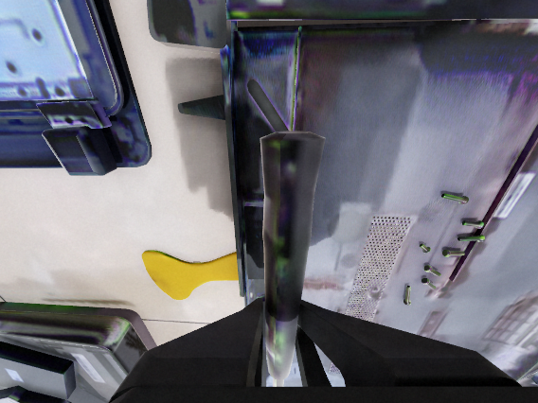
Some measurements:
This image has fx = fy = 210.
**If the gripper were to line up with the small black drive at 11,359, would it shift left or right?**
Left.

**How far should I advance the hand so its fingertips are level with the small black drive at 11,359, in meters?**
About 0.060 m.

